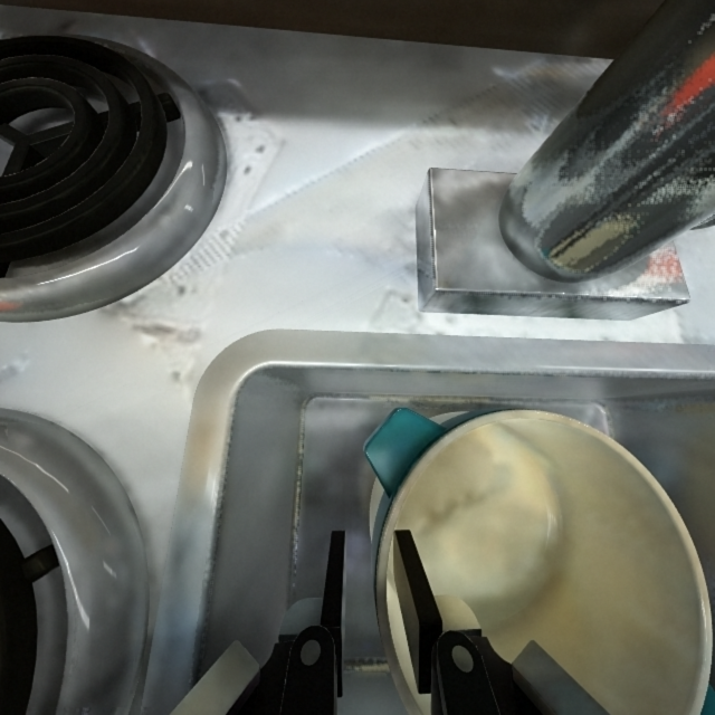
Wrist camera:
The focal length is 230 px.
[request] I need to center on the point at (477, 484). Shift left or right? Tell me briefly.
[reply] My answer: right.
[request] Relative to my fingertips, how far to the side is the point at (422, 532)? Tell me briefly.
[reply] Probably 33 mm to the right.
[request] How far into the scene is the point at (477, 484), counting from the camera? Tell me briefly.
[reply] 142 mm.
[request] In the direction the gripper is pointing, how far off is the point at (422, 532)? Tell me briefly.
[reply] Still 31 mm.
[request] Verify: TCP axis passes within 39 mm of the point at (482, 524). Answer yes or no.
[reply] No
[request] What's the forward offset of the point at (482, 524) from the fingertips along the tool axis? Tell me briefly.
[reply] Approximately 34 mm.
[request] vertical offset, wrist-cam image, gripper line to the point at (477, 484)
Tell me briefly.
[reply] Estimate: 8 mm up.
